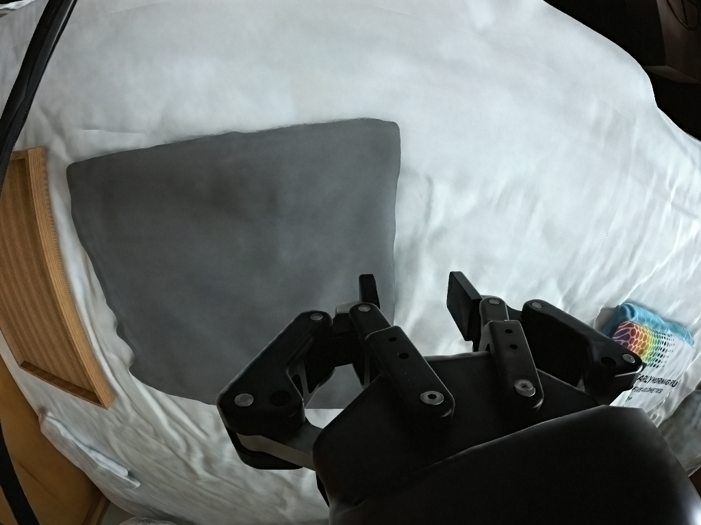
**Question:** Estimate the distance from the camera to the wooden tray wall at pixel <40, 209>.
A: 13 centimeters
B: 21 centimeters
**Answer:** B: 21 centimeters

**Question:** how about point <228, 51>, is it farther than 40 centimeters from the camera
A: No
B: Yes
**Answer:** A: No

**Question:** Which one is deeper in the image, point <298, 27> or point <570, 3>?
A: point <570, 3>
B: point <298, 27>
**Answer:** A: point <570, 3>

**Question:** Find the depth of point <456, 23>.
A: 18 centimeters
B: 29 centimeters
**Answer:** A: 18 centimeters

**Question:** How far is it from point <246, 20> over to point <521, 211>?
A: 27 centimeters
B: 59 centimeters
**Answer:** A: 27 centimeters

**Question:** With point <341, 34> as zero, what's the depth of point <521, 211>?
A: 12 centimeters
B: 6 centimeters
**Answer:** B: 6 centimeters

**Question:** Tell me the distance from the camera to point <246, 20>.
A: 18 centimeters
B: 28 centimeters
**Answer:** A: 18 centimeters

